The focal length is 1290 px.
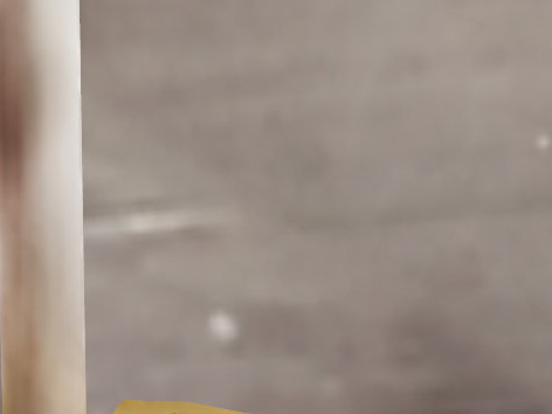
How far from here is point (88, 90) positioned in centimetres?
24.2

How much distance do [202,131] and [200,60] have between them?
14 mm

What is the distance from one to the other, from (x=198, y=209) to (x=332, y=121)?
3.2 centimetres

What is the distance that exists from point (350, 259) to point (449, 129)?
0.032 metres

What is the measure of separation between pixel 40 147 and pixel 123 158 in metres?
0.162

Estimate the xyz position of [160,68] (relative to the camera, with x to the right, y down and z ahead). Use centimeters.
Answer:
(-2.1, -2.6, 23.9)

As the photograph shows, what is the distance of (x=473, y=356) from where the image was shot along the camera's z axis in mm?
258

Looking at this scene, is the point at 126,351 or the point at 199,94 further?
the point at 126,351

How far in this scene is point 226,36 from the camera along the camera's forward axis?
0.237 m

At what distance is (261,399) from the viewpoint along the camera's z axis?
264 millimetres

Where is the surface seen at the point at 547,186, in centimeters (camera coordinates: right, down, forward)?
(5.1, -0.4, 24.4)

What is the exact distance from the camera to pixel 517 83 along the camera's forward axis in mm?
237

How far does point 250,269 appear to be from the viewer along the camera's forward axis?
0.254m

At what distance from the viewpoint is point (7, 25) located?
0.274ft

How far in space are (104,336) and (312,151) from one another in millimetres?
58

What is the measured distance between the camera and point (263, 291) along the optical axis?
10.05 inches

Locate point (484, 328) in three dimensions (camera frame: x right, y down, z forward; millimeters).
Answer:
(41, 24, 256)

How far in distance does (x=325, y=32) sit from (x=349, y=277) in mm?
49

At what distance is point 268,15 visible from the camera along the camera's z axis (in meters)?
0.235
